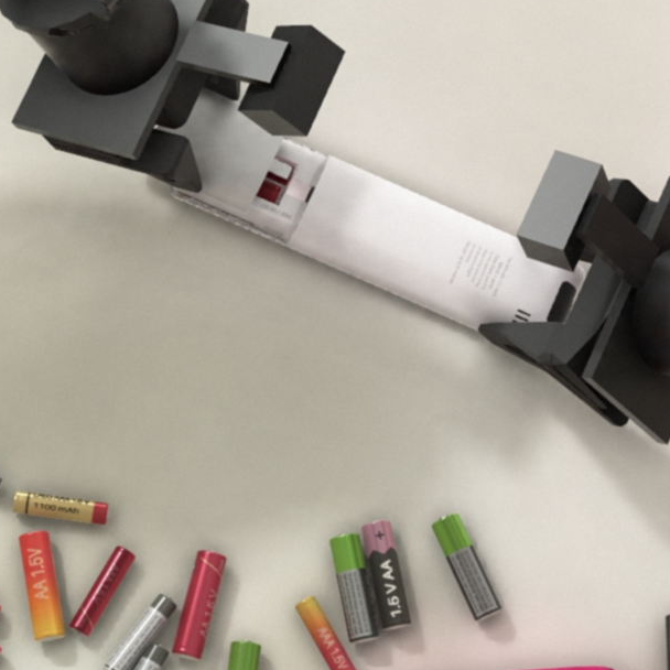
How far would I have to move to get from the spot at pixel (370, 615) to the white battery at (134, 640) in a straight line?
11 centimeters
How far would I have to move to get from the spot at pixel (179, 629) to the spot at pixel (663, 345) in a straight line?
25 centimeters
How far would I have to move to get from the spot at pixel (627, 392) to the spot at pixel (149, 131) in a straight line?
24 centimeters
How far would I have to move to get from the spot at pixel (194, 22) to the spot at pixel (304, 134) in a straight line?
7 centimeters
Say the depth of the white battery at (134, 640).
131 centimeters
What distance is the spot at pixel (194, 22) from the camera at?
125 centimeters
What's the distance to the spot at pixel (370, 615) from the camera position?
132 centimeters
